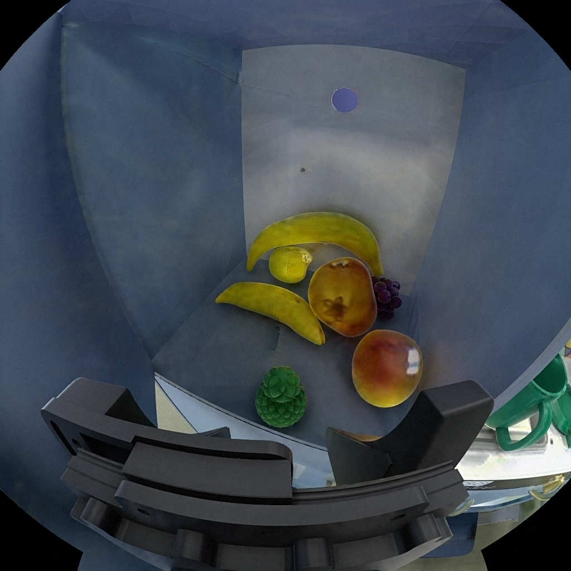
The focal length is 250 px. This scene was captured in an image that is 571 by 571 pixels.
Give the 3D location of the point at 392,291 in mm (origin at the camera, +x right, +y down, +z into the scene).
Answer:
(127, 8, 273)

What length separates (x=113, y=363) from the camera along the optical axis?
5.17 inches

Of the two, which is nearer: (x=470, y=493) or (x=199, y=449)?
(x=199, y=449)

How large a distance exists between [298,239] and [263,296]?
87 mm

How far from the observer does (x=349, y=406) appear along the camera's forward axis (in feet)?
0.668

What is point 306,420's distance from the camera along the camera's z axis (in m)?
0.193

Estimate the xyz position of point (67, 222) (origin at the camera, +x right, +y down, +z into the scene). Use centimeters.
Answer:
(-12.3, -3.6, 9.7)

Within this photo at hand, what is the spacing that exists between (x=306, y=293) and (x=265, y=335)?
9.1 centimetres

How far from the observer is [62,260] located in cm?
9.0

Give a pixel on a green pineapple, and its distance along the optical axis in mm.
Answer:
[279, 385], 154 mm

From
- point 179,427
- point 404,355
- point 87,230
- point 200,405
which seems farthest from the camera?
point 179,427

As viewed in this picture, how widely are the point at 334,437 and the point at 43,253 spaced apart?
0.176m

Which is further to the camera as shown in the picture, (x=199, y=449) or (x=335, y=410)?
(x=335, y=410)

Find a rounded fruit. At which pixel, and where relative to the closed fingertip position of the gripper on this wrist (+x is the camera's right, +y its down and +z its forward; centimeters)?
[347, 307], offset (6.3, -7.5, 8.7)

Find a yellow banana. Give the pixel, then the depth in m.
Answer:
(352, 241), 0.276 m

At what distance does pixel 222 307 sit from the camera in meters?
0.302

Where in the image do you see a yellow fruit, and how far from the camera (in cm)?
(303, 325), 24.4 cm

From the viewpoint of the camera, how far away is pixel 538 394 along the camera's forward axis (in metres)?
0.125

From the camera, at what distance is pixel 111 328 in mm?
143

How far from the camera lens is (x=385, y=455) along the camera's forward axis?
60mm

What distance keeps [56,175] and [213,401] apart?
213mm
